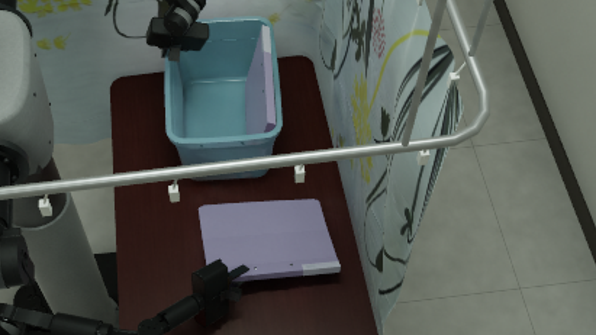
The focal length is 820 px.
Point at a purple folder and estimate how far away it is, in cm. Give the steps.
Pixel: (290, 237)
Endpoints: (203, 244), (329, 235)
Span in the image = sqrt((329 - 203)^2 + (244 - 235)^2) = 126 px
Actual span: about 31.8 cm
Depth = focal length * actual span / span in the image = 820 * 31.8 / 126 = 207.0 cm
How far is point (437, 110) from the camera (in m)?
1.27
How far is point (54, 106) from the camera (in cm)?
251.0
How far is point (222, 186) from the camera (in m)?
2.19
